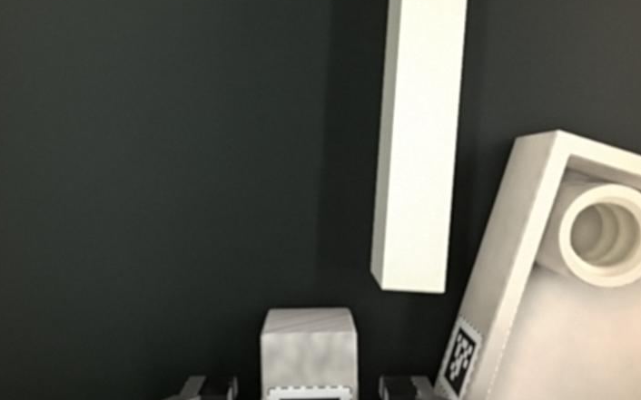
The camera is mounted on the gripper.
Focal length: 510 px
Operator: Please report the distance between the lens and the point at [471, 380]. In inches, please. Reply in plain English.
Robot: It's about 6.4 in away.
Operator: Give me the depth of the point at [84, 355]. In inches, please. Reply in plain English.
Robot: 7.5 in from the camera.
Operator: What's the camera's distance to the point at [158, 216], in inches? Reply in plain English.
Robot: It's roughly 7.4 in from the lens.
Operator: Check whether the distance from the camera to the point at [374, 54] exceeds 11 in.
Robot: nope
Operator: Range to the point at [152, 113], in inches? Reply in plain English.
Robot: 7.3 in or so.
Operator: What is the Euclidean distance between the point at [152, 113] and the point at [374, 54], in inches? Reply in plain English.
Robot: ~3.3 in
Operator: Please estimate how far the point at [471, 380] lies from the point at [84, 355]. In inches, please. Reply in plain English.
Robot: 5.5 in
